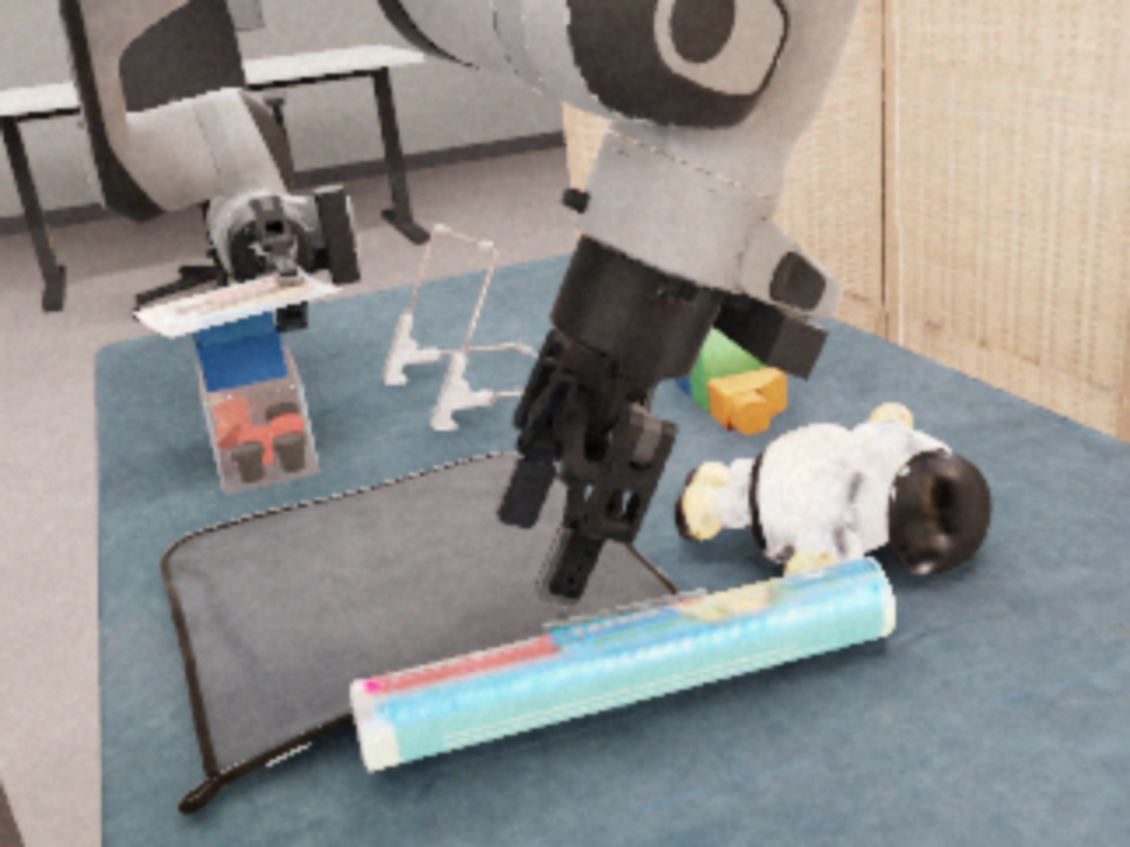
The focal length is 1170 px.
- How much length does the plastic food wrap roll at (806, 617) have? Use meters. Round it. Tell me briefly.
- Roughly 0.29 m at its longest.
- The orange toy block at (753, 404) is how far from the camera? Use meters. Round it. Tell me briefly.
- Close to 0.93 m.
- Find the depth of the blue block at (243, 341). Use meters. Round it. Tell me briefly.
- I'd say 0.90 m.
- The plastic food wrap roll at (806, 617) or the clear plastic box at (246, 449), which one's closer? Tell me briefly.
- The plastic food wrap roll, I think.
